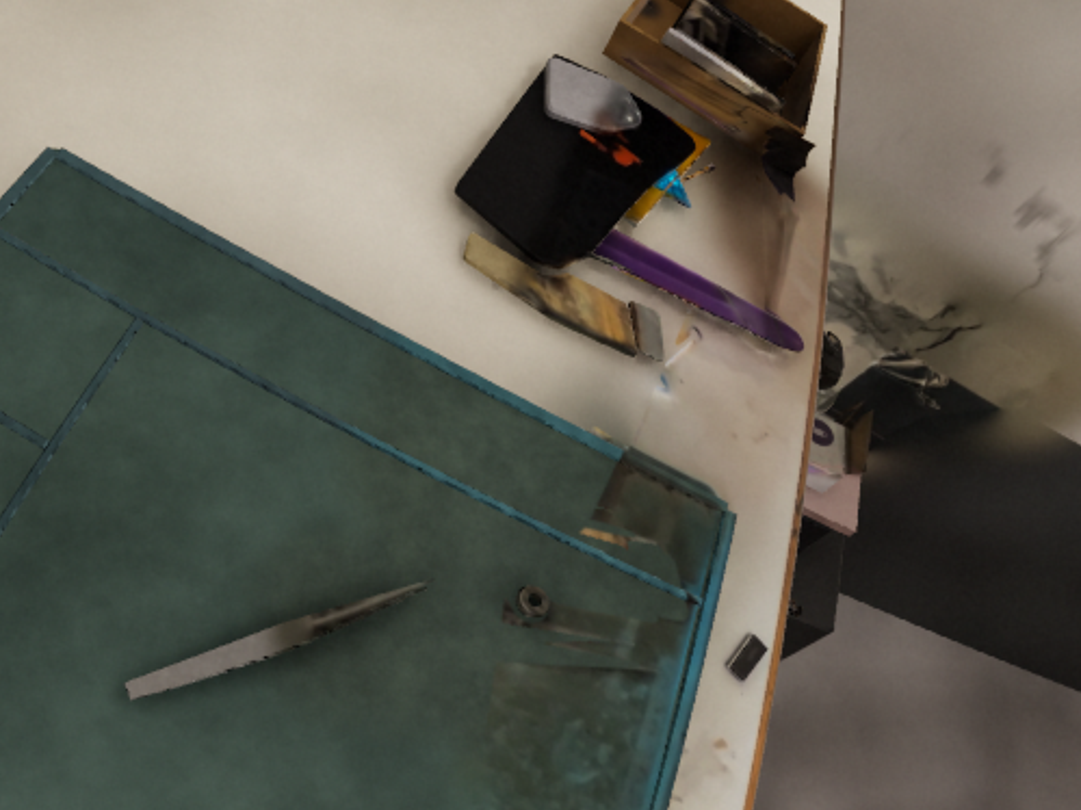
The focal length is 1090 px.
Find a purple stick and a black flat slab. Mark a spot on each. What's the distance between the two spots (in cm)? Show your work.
Purple stick: pixel (670, 273), depth ~ 53.9 cm
Black flat slab: pixel (529, 172), depth ~ 53.5 cm
Difference in the image plane ~ 8.6 cm
Depth difference = 53.9 - 53.5 = 0.4 cm
Straight-line distance = sqrt(difference in the image plane**2 + depth difference**2) = sqrt(8.6**2 + 0.4**2) = 8.6 cm
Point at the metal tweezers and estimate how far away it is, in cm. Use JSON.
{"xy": [261, 639], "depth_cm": 35.0}
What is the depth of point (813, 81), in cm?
62.0
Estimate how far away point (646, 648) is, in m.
0.41
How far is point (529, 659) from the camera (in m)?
0.39
